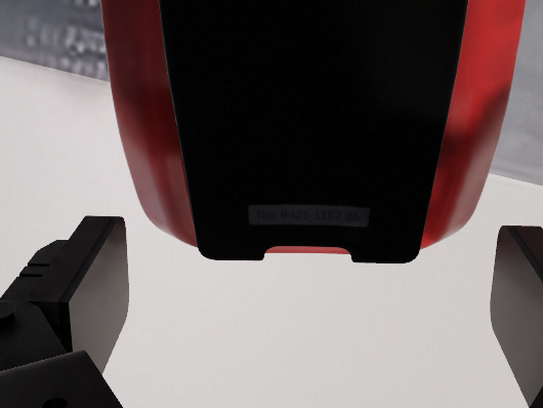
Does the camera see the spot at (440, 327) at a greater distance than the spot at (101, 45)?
Yes.
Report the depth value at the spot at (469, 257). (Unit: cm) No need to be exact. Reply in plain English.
33 cm.
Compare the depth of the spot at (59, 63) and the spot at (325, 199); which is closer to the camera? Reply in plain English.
I'd say the spot at (325, 199).
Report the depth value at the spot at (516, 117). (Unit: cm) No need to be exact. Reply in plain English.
That's 27 cm.
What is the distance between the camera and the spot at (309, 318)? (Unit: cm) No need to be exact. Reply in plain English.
I'd estimate 36 cm.
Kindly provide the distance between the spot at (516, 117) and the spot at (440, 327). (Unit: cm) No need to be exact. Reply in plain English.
Roughly 13 cm.
